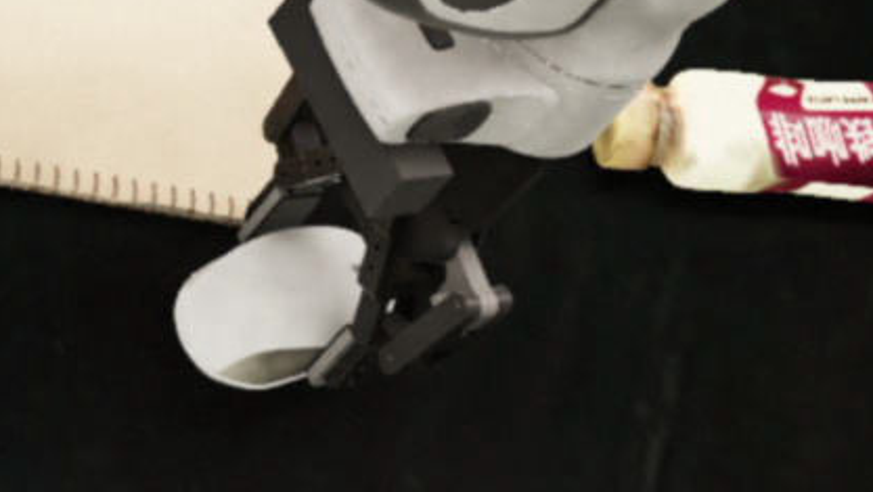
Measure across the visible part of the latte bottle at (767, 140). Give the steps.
Physical span ≈ 5.2 cm
Endpoints: (764, 192), (772, 77)
Span in the image = √((772 − 764)² + (192 − 77)²) = 115 px
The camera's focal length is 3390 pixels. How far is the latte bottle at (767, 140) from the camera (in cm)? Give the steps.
Depth = focal length × physical span / span in the image = 3390 × 5.2 / 115 = 153.3 cm
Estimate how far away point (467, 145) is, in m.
1.26
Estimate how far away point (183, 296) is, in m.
1.38
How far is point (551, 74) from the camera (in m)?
1.23
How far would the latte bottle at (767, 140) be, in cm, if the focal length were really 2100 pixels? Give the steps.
Depth = focal length × physical span / span in the image = 2100 × 5.2 / 115 = 95.0 cm
